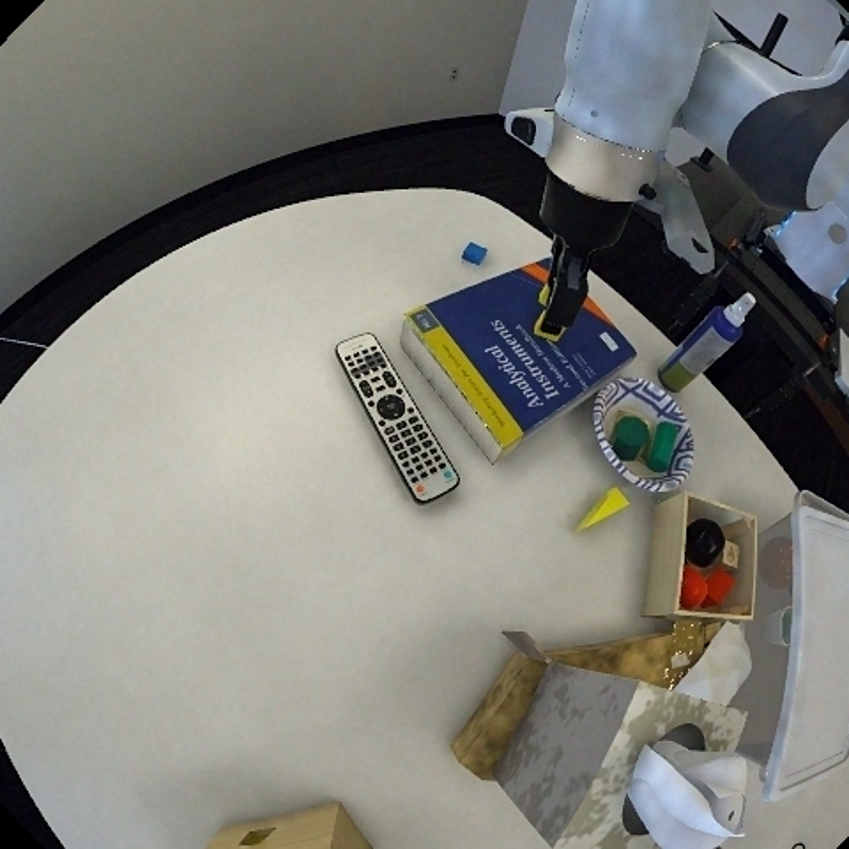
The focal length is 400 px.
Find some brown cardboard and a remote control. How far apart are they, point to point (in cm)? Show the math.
Brown cardboard: at (671, 662), depth ≈ 29.3 cm
Remote control: at (400, 425), depth ≈ 40.0 cm
Offset in the image plane ≈ 34.8 cm
Depth offset = 40.0 - 29.3 = 10.7 cm
Distance = √(offset in the image plane² + depth offset²) = √(34.8² + 10.7²) = 36.4 cm
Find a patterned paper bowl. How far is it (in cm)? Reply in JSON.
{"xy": [658, 405], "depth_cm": 46.5}
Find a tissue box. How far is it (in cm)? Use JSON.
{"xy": [665, 787], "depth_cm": 11.8}
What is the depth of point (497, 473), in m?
0.417
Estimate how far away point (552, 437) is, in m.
0.446
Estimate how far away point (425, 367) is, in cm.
44.2
